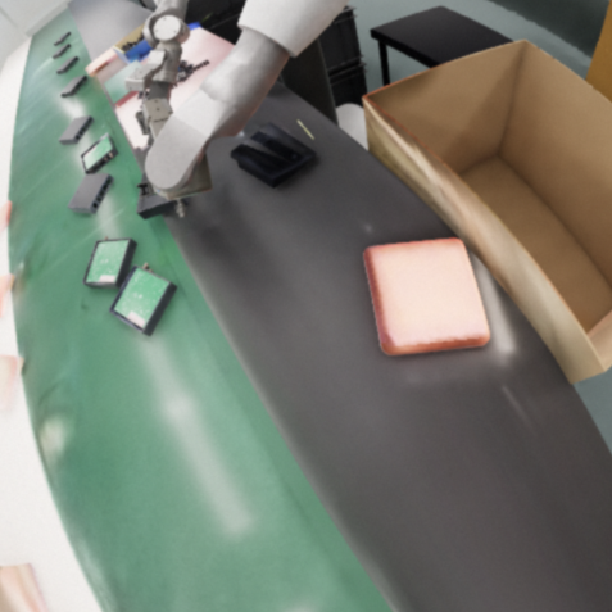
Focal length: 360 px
(1) Is the point at x=412, y=41 farther from the camera than the rounded square slab @ x=417, y=303, or is it the other way around?
Solution: the point at x=412, y=41
(2) Could you estimate how far the point at x=372, y=131 is from the camera?
Solution: around 0.598 m
(3) Given the point at x=163, y=130 and the point at x=558, y=232, return the one closer to the camera.
Solution: the point at x=163, y=130
(4) Given the point at x=300, y=45 and the point at x=390, y=98, return the one closer to the camera.
Solution: the point at x=300, y=45
(5) I want to know how far the point at x=457, y=298 is from the camera.
Solution: around 0.470 m
(6) dist the rounded square slab @ x=417, y=303 to the point at x=457, y=298?
Solution: around 0.058 m
